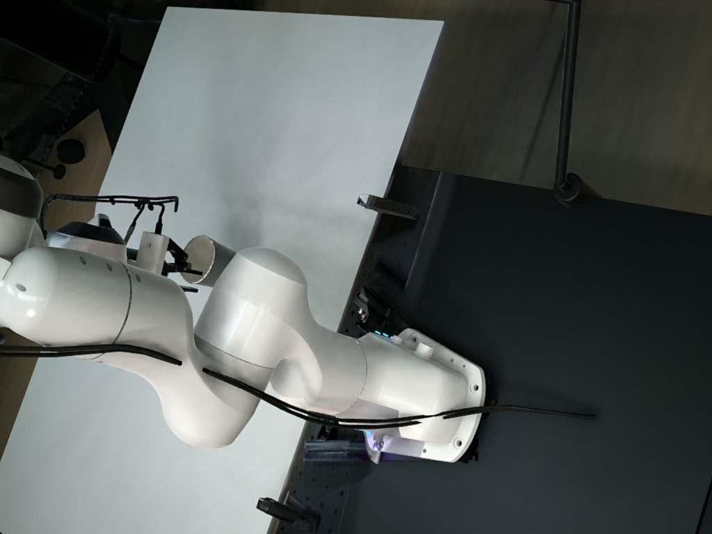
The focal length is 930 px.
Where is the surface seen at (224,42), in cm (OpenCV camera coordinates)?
(-27.7, -47.1, 196.1)

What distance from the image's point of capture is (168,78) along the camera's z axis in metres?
2.047

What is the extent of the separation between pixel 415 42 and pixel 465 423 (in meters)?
0.702

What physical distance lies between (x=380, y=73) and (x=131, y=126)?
68.8cm

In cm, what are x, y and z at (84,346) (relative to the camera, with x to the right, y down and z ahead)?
(-27.4, 8.0, 94.2)

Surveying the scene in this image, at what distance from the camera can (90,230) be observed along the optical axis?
4.368ft

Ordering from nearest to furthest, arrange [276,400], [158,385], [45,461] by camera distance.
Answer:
1. [158,385]
2. [276,400]
3. [45,461]

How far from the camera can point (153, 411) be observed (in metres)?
1.796

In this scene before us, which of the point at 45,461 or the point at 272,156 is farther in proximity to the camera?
the point at 45,461

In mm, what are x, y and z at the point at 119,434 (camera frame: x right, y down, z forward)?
(-466, 329, 1839)

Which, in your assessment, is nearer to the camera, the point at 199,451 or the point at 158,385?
the point at 158,385

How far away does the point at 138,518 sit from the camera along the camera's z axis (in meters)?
1.744

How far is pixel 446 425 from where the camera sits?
1270 millimetres

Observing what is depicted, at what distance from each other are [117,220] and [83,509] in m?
0.609

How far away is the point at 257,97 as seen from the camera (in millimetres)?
1850

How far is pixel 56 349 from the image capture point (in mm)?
936

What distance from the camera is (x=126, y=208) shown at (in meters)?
2.017

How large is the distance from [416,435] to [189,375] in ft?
1.195

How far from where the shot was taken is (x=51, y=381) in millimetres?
2020

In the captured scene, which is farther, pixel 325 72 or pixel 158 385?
pixel 325 72

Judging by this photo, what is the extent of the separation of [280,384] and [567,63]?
1.800ft

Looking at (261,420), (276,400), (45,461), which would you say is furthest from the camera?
(45,461)

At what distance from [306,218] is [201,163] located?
34.1cm
